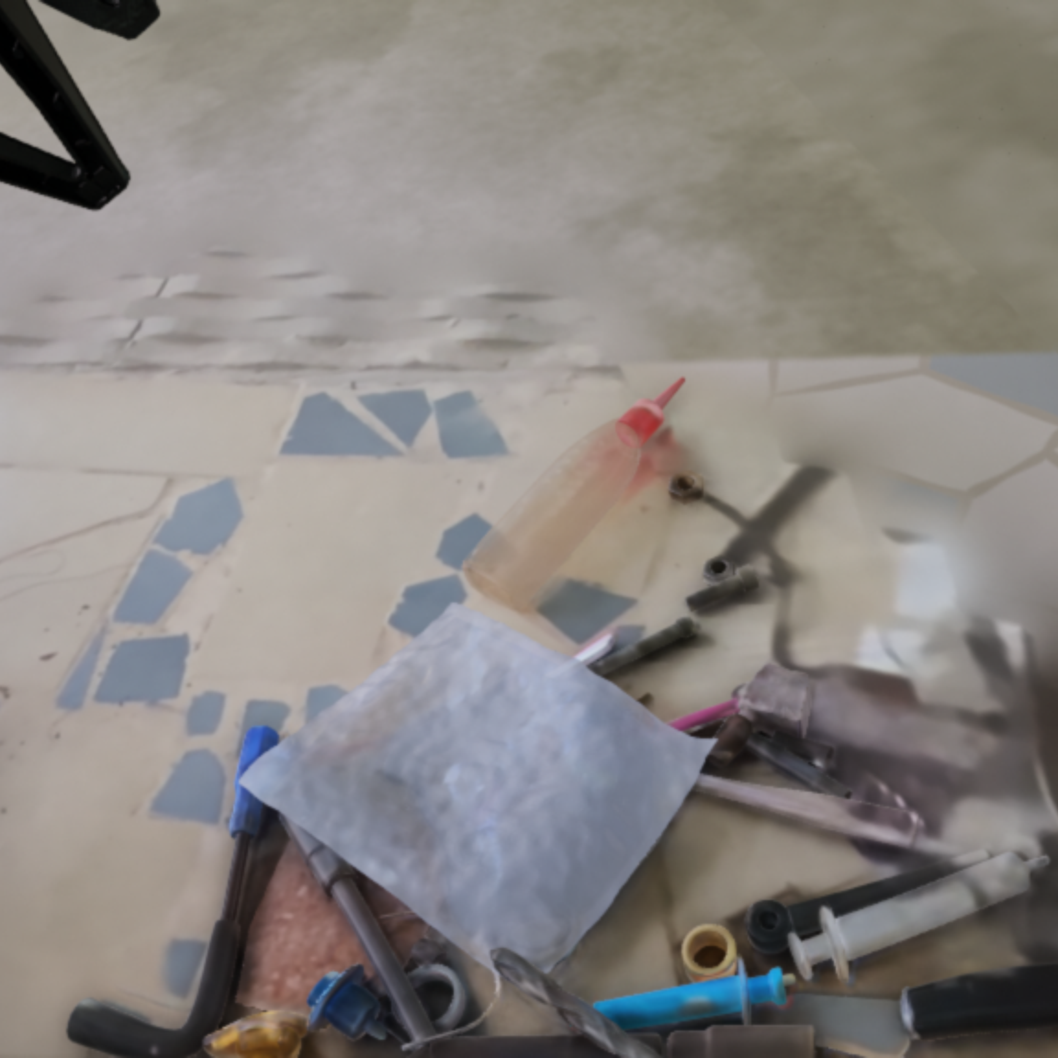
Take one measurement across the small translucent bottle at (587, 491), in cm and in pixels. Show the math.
True span ≈ 3.6 cm
Edge pixels: (554, 461), (608, 510)
Span in the image = √((608 − 554)² + (510 − 461)²) = 73 px
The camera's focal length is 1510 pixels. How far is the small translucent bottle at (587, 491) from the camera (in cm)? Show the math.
Distance = focal length × true span / span in the image = 1510 × 3.6 / 73 = 74.5 cm
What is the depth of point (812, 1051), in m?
0.522
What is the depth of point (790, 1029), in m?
0.529
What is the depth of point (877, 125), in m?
0.915
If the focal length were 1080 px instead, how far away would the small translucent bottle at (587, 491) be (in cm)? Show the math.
Distance = focal length × true span / span in the image = 1080 × 3.6 / 73 = 53.3 cm
